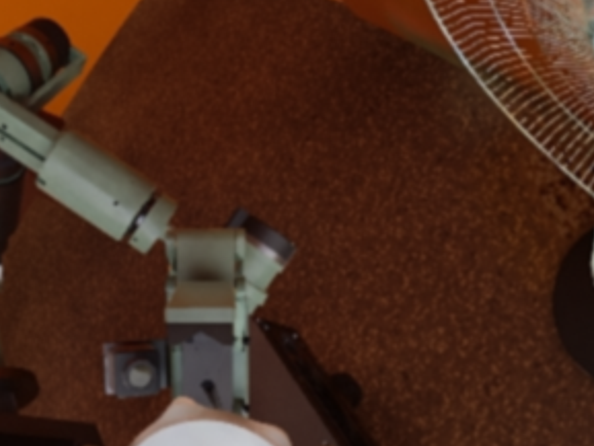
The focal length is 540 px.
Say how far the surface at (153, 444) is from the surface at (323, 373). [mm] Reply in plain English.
From the surface at (153, 444) to the surface at (323, 373) it is 825 millimeters.
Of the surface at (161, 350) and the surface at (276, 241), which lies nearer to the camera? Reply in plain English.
Looking at the surface at (161, 350) and the surface at (276, 241), what sits nearer the lens is the surface at (161, 350).
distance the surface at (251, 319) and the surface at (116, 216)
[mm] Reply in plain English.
In the real scene, the surface at (251, 319) and the surface at (116, 216) are separated by 481 millimeters, point to point.
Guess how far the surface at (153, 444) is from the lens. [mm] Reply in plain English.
Along the camera's viewing axis, the surface at (153, 444) is 117 millimeters out.
